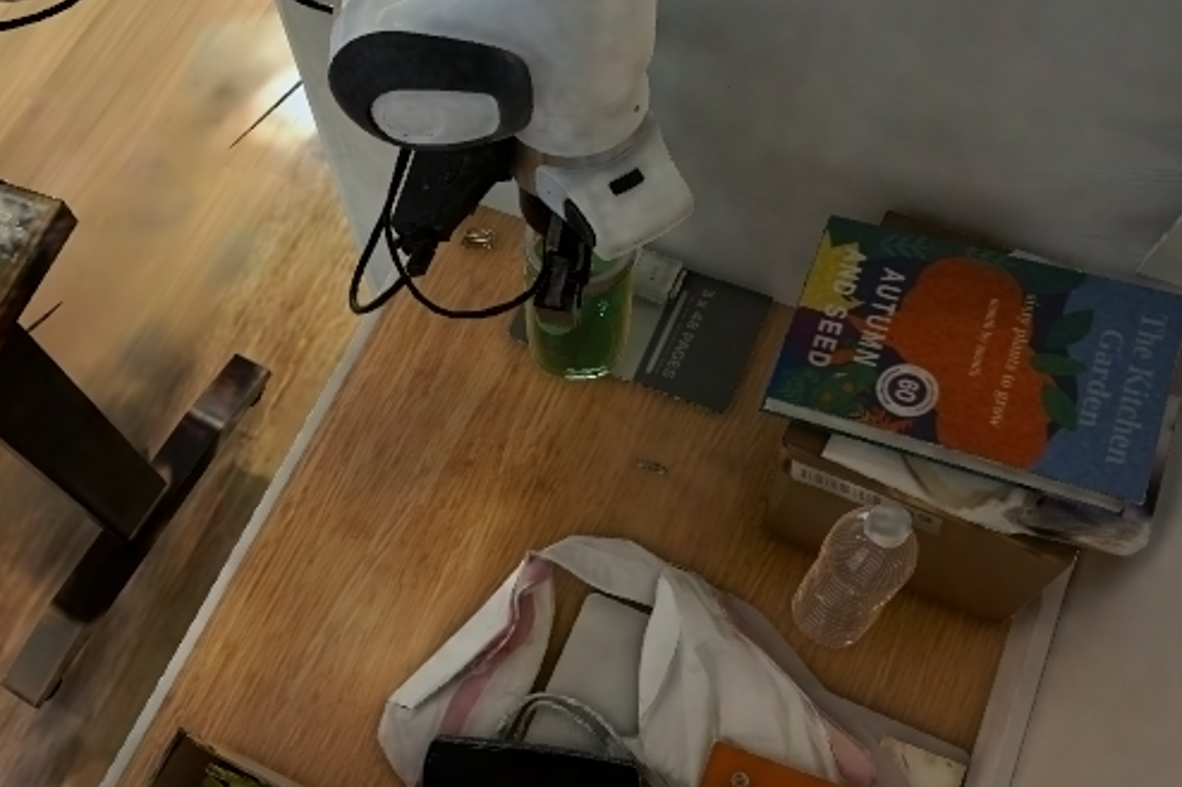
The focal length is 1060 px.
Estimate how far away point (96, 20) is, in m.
2.239
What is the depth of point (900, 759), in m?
0.806
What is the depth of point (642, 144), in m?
0.629
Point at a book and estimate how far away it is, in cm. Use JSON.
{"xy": [1008, 393], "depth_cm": 69.6}
